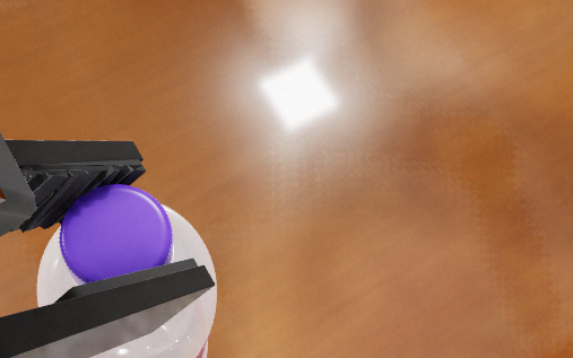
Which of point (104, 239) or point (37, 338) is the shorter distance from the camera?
point (37, 338)
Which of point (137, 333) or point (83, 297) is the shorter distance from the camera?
point (83, 297)
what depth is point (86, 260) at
0.208 m
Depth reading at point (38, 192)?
0.200 m
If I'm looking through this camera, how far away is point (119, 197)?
0.215 m
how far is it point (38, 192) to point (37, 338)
0.049 m
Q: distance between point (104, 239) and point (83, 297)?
0.035 m
